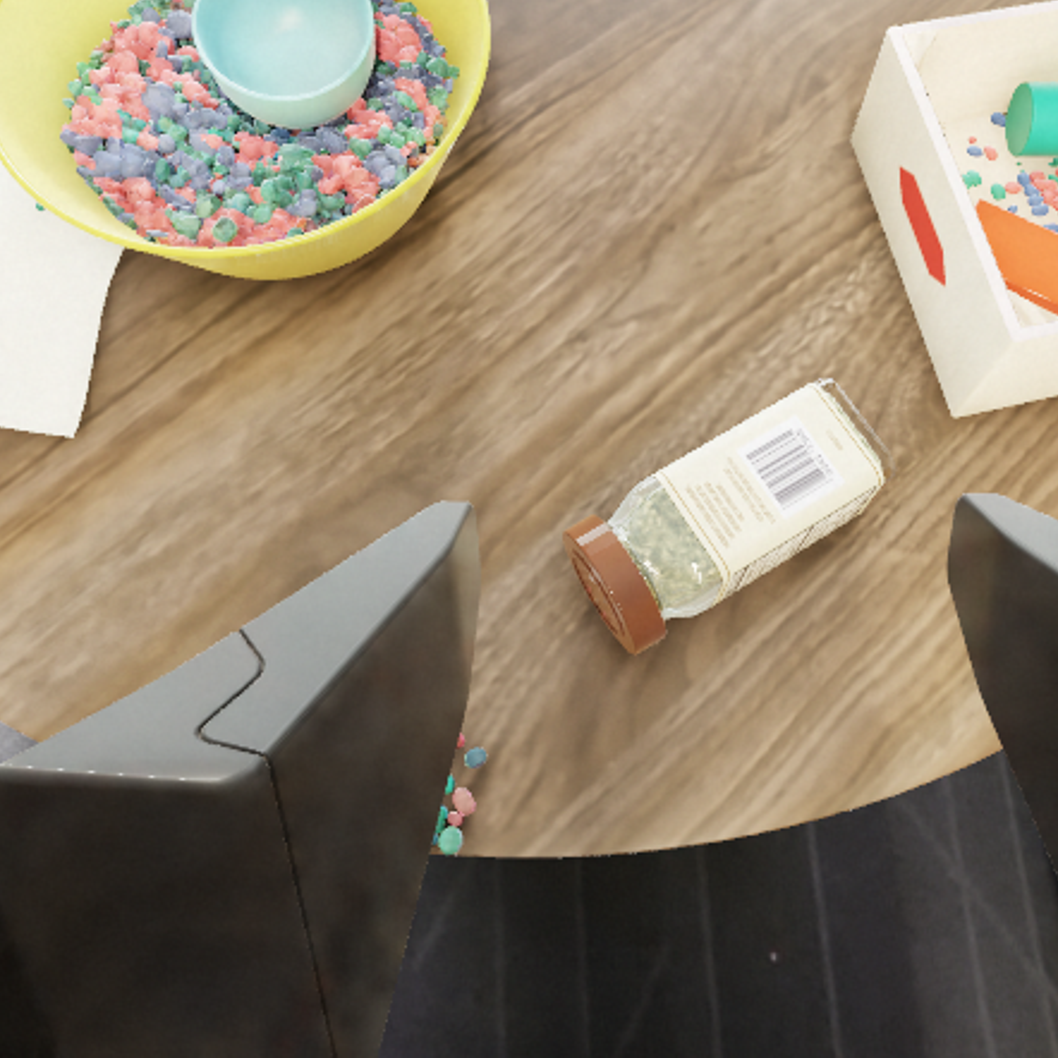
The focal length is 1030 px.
narrower than 3 centimeters, the jar @ x=779, y=460? -> no
which is nearer, the jar @ x=779, y=460 or the teal measuring scoop @ x=269, y=32 -> the jar
Length of the jar @ x=779, y=460 (longest side)? (Unit: cm) Roughly is fine. -> 9 centimeters
Please report the distance between the lens and the wooden box @ x=977, y=73. (Unit: cm) Roughly is fine. -> 41 centimeters
